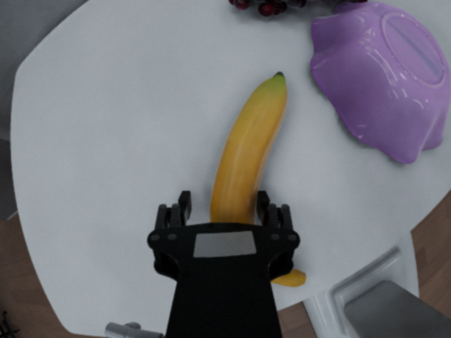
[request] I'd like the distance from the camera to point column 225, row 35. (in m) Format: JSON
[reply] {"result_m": 0.222}
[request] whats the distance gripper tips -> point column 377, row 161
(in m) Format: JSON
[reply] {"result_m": 0.165}
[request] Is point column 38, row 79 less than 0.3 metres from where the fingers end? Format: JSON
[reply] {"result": false}
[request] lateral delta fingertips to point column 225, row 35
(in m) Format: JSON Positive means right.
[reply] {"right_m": 0.002}
